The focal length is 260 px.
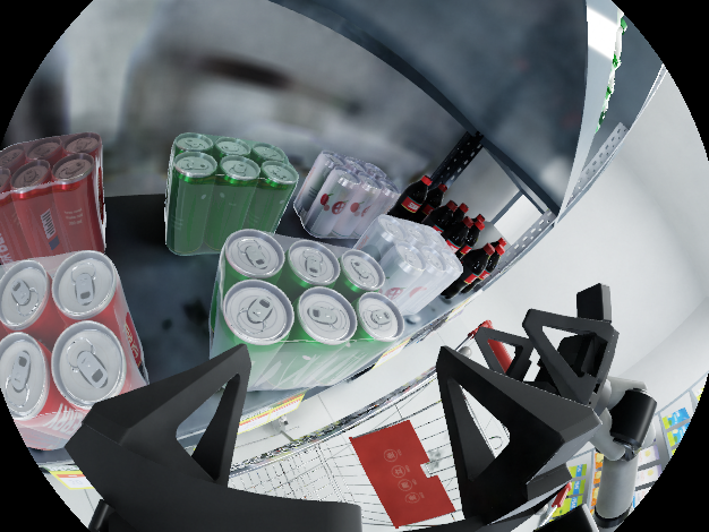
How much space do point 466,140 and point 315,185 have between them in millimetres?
581

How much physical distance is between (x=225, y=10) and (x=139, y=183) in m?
0.314

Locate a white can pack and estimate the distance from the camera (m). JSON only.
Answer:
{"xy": [335, 188], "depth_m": 0.421}

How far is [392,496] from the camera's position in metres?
0.410

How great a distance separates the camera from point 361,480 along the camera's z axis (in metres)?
0.924

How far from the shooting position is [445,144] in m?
0.724

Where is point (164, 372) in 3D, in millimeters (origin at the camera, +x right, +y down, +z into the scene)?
(-200, 113, 202)

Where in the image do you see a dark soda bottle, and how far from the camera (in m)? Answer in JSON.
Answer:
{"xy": [442, 216], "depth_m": 0.591}

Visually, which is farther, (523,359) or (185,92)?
(185,92)

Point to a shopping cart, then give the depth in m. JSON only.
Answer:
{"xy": [391, 458], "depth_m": 0.448}

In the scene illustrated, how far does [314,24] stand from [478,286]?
2.699 feet

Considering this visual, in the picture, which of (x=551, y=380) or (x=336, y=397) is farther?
(x=336, y=397)

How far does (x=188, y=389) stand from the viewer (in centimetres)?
5.9

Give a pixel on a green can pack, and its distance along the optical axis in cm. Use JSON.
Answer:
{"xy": [198, 194], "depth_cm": 24.7}

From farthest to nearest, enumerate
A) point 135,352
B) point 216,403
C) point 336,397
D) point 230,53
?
point 336,397
point 230,53
point 216,403
point 135,352

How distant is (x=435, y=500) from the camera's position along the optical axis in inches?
14.46

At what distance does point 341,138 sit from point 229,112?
25.5 centimetres

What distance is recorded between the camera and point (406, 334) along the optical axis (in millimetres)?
445

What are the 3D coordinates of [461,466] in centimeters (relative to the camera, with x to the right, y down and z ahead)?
(4.3, 8.0, 7.4)

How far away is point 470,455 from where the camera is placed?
75 millimetres

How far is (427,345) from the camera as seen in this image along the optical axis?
1.825m
